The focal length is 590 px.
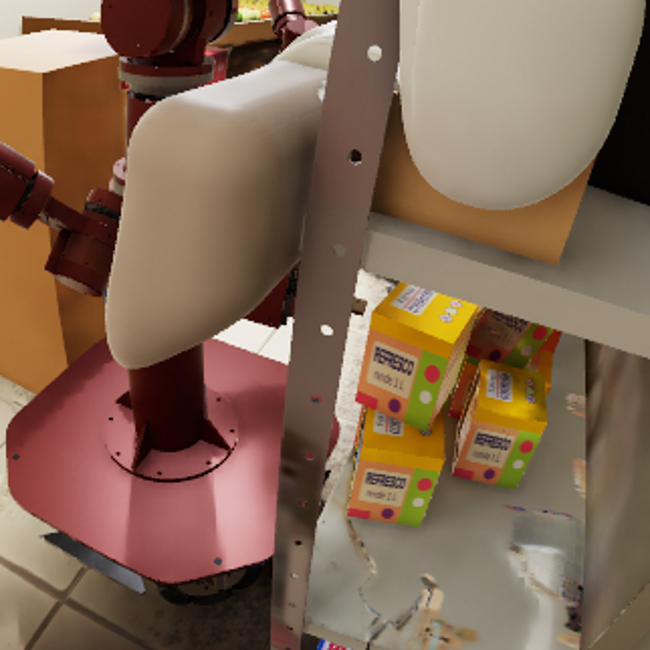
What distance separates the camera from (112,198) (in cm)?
58.6

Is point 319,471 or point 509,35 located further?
point 319,471

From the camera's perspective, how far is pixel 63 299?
3.889ft

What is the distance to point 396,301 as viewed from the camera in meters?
0.569

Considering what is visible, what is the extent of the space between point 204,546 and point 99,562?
194 mm

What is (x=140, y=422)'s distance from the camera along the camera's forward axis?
97.2cm

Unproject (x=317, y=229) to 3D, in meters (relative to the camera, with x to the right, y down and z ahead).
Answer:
(-0.004, -0.048, 0.298)

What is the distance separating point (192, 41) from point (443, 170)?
1.776 ft

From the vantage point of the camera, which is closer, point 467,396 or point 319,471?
point 319,471

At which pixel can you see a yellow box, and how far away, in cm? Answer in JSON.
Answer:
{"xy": [495, 414], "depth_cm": 62.7}

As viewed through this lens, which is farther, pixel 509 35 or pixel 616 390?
pixel 616 390

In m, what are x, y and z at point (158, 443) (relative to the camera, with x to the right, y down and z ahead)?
(-0.288, 0.200, 0.981)

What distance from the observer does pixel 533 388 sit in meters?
0.666

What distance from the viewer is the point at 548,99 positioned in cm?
20.1

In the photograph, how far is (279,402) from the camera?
1.146 m

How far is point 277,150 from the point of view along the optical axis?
0.259 metres

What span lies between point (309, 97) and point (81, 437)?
34.81 inches

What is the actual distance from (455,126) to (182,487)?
85.6 cm
